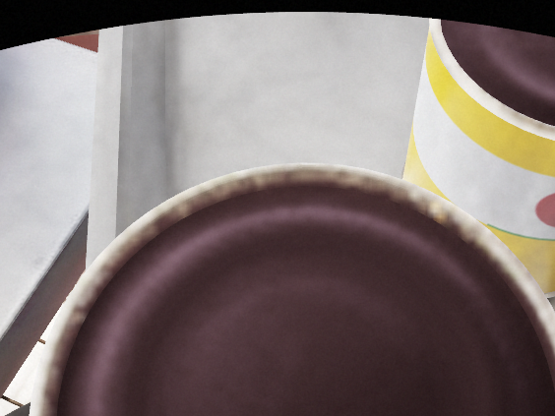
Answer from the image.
Operator: How far does the camera sit from point (153, 87), in m?
Robot: 0.274 m
Operator: Between point (313, 347) and point (379, 291), how far is it, in m?
Robot: 0.014 m
Operator: Point (332, 147) — depth, in m?
Robot: 0.264 m
Operator: Depth estimate for point (336, 186), please. Use m.
Robot: 0.120 m
Operator: What's the camera depth reading for point (551, 101), in m?
Robot: 0.165 m
Operator: For my depth test, please say which of point (379, 291) and point (514, 224) is the farther object.
Robot: point (514, 224)
Operator: Calculate the distance from point (514, 224) to point (153, 87). Use m.
Robot: 0.144 m
Operator: How far away does point (313, 347) sit from the point where this was shot, in m?
Robot: 0.105 m
